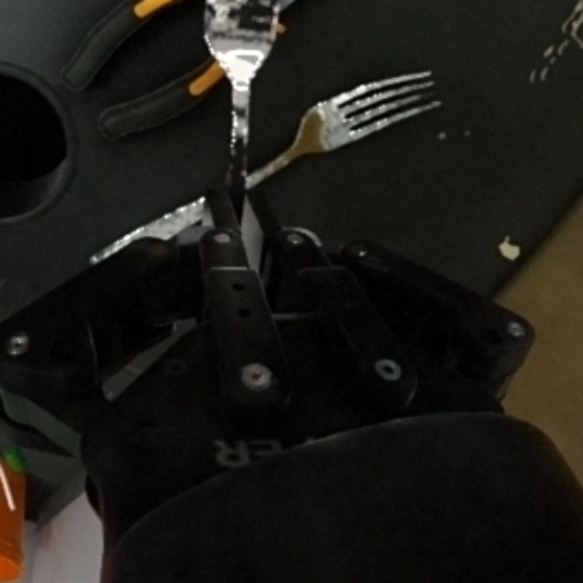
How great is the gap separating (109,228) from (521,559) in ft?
0.732

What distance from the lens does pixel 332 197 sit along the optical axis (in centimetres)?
25.0

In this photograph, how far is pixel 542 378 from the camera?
28.0 cm

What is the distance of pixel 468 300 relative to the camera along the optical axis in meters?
0.120

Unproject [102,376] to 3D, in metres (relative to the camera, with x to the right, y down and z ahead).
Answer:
(-0.045, 0.021, 0.108)

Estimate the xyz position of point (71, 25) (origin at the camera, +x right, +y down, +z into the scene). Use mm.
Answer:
(-87, -112, 163)

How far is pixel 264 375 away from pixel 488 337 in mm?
62

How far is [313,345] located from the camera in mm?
101

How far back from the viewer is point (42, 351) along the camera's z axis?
0.260 ft

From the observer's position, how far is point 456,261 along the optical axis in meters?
0.305

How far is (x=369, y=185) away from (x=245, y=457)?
0.666 ft

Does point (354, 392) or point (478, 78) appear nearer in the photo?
point (354, 392)

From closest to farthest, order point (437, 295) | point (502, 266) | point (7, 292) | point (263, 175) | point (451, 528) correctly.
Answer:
point (451, 528), point (437, 295), point (263, 175), point (502, 266), point (7, 292)

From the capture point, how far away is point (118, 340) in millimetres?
109

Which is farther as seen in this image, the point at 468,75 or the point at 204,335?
the point at 468,75

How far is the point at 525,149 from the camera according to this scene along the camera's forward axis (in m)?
0.274

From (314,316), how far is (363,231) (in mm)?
166
